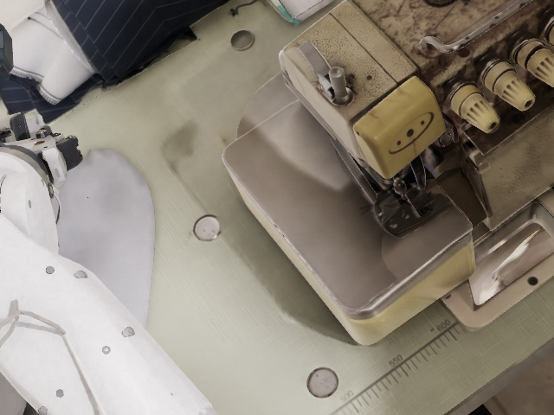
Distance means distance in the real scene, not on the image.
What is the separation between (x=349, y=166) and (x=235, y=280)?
16.2 cm

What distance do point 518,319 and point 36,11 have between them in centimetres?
56.1

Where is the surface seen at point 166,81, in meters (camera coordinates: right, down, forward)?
(-0.109, -0.124, 1.089)

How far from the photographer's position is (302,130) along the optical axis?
924 mm

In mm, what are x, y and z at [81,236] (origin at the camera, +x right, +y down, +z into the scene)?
(-181, 27, 1020)

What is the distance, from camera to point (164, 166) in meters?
1.04

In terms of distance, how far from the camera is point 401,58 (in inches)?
31.45

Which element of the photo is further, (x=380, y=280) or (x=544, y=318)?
(x=544, y=318)

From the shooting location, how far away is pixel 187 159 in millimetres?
1042

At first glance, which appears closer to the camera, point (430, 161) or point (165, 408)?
point (165, 408)

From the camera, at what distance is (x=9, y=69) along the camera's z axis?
860 mm

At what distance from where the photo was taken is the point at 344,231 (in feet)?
2.86

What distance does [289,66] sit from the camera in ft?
2.75

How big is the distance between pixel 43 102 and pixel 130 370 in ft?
1.64

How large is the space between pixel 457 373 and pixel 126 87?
0.44 meters

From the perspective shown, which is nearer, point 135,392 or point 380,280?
point 135,392

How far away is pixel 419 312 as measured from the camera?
3.038ft
